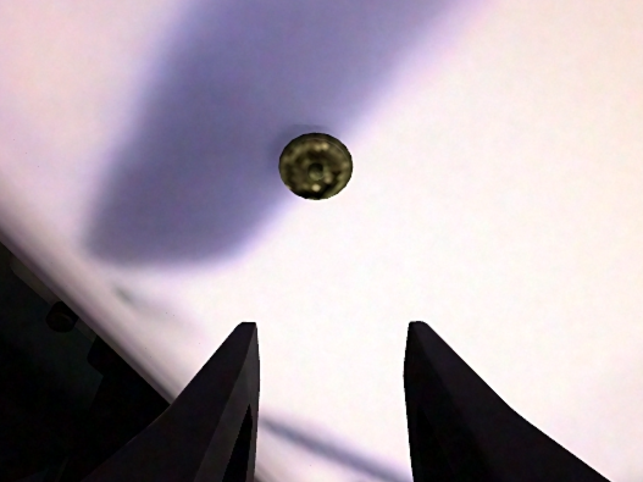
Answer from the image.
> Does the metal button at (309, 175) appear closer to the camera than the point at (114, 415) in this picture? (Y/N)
Y
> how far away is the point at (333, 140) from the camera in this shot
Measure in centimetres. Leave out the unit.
14.0
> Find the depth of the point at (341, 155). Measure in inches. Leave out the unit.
5.6
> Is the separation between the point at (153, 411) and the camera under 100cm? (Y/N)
Y
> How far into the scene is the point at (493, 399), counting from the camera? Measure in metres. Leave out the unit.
0.074
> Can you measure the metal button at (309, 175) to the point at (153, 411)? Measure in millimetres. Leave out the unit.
606
